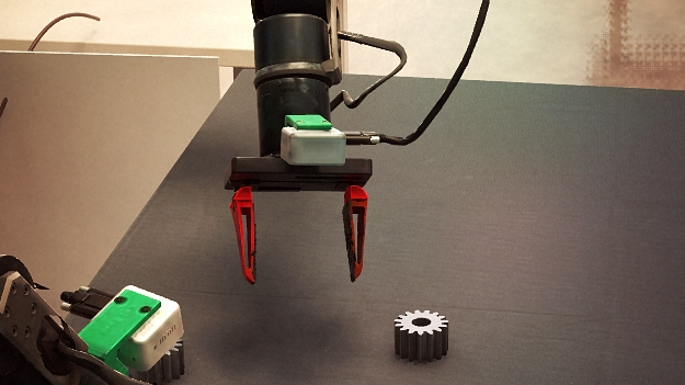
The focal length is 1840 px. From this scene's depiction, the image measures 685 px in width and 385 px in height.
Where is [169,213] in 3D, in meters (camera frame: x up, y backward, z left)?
(-0.019, -1.712, 0.161)

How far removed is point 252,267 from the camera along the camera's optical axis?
139.7 centimetres

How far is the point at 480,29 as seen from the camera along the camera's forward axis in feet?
4.36

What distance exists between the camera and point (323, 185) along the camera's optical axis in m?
1.44

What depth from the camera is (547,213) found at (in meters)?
1.70

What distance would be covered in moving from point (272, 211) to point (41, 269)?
2.882 ft

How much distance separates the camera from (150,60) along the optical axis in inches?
92.87

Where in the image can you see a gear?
[418, 330]

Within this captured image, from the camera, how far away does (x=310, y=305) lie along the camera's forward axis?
1.53 m

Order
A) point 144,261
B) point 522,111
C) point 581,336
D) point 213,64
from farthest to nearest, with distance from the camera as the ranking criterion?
1. point 213,64
2. point 522,111
3. point 144,261
4. point 581,336

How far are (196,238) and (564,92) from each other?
0.52m

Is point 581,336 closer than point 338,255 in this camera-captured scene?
Yes

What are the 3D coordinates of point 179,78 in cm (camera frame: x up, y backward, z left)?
(14.6, -236.4, 21.0)

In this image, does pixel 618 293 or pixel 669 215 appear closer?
pixel 618 293

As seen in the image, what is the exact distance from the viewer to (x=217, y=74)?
92.56 inches

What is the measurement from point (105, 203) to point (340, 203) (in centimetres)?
79.4

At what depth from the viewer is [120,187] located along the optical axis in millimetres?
2442

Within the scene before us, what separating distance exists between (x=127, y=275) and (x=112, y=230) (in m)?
0.89
